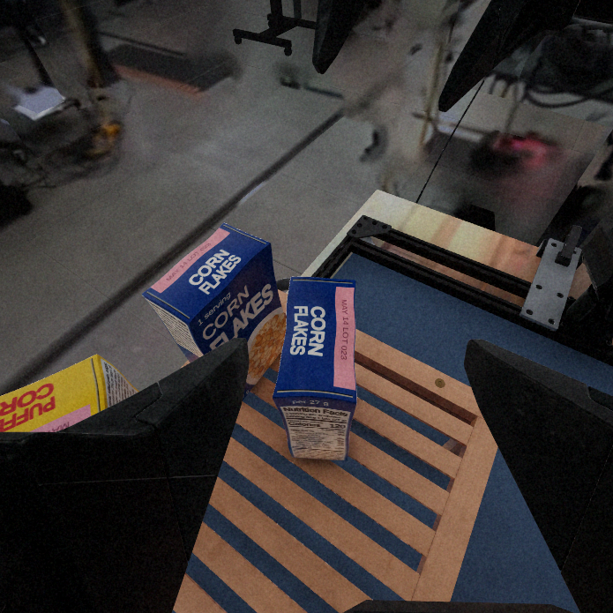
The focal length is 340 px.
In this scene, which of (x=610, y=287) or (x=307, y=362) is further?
(x=610, y=287)

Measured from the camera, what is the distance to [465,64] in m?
0.155

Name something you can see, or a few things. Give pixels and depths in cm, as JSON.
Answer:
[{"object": "blue cereal box", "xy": [321, 377], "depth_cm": 16.4}, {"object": "wooden slatted shelf", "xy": [451, 528], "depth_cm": 23.1}]

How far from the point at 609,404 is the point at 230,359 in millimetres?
85

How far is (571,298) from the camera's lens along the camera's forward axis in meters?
0.498

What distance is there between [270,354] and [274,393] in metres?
0.134

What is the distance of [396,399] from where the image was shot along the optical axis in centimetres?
28.2

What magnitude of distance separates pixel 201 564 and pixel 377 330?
0.350 m

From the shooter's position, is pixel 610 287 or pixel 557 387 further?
pixel 610 287

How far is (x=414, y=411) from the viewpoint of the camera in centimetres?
27.6

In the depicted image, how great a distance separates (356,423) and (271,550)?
0.227 meters

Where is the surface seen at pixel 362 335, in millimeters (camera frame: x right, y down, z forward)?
(52, 27, 319)

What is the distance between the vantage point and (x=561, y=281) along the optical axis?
0.517 m

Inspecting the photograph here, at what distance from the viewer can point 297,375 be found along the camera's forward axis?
0.165 meters

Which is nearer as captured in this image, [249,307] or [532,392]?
[532,392]

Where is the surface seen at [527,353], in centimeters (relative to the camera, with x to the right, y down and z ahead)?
(31.5, 6.6, 48.1)

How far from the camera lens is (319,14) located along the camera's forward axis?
179mm

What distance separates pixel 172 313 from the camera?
0.191 m
